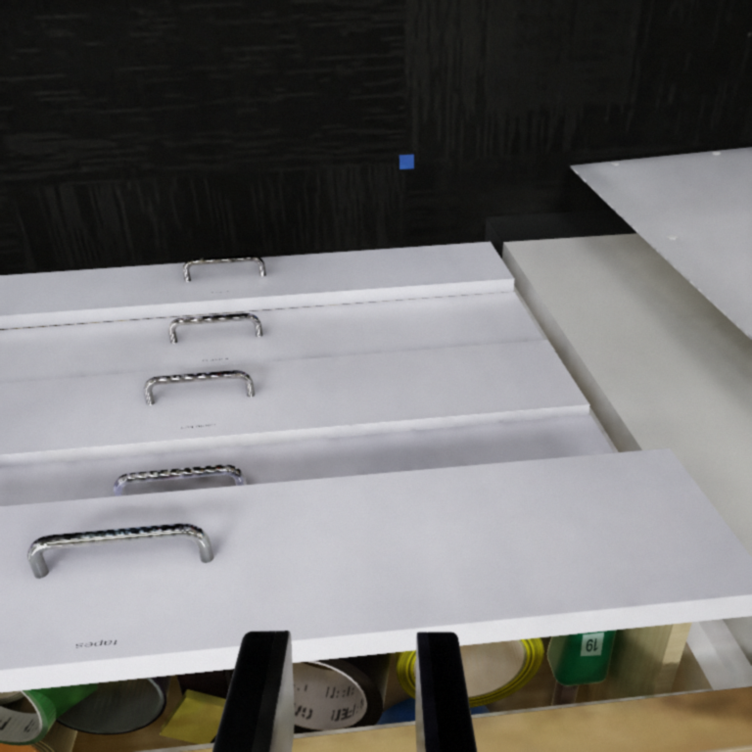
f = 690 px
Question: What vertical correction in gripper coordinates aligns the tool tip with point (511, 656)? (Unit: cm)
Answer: 25.5 cm down

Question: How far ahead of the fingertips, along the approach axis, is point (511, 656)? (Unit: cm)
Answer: 34.5 cm

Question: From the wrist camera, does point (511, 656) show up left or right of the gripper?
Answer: Right

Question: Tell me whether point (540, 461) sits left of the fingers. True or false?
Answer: False

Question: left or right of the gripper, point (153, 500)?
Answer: Left

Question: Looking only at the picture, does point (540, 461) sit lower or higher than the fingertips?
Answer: Higher

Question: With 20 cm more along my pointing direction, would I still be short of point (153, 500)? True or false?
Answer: True

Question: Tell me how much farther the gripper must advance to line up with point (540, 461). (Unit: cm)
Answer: 36.5 cm

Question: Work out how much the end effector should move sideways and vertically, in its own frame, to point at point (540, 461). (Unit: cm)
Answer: 12.4 cm right, 10.5 cm down

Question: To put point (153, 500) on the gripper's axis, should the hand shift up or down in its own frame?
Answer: Down

